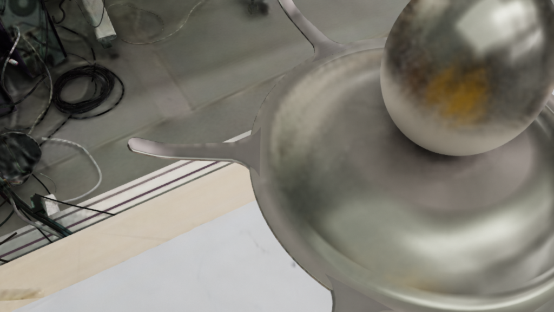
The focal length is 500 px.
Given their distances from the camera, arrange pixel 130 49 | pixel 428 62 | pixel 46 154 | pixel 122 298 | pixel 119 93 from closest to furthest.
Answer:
pixel 428 62 → pixel 122 298 → pixel 46 154 → pixel 119 93 → pixel 130 49

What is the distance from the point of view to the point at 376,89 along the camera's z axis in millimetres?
119

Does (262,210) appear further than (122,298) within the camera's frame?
No

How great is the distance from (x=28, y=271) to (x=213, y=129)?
0.99 m

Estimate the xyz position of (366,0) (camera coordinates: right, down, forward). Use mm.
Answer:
(343, -593, 1921)

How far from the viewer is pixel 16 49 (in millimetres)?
1596

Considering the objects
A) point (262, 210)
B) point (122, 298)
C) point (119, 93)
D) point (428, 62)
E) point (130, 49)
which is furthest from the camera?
point (130, 49)

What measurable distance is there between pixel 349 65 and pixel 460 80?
0.05 m

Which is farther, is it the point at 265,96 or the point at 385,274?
the point at 265,96

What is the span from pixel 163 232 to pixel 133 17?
1.51 metres

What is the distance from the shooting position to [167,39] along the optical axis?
180.6 cm

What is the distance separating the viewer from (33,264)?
0.56 meters

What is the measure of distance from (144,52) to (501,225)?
178.1 centimetres

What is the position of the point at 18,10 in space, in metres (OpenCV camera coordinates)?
(-0.791, -0.446, 1.535)

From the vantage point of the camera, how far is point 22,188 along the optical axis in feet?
4.61

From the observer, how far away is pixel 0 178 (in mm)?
1387

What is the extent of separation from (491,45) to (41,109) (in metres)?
1.72

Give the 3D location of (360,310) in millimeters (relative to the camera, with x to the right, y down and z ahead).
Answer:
(16, 29, 95)

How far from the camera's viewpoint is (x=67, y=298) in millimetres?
516

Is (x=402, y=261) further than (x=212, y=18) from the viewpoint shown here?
No

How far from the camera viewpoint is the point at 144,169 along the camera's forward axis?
4.716 feet

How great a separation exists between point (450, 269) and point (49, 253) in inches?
22.25

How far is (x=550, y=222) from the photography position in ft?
0.34
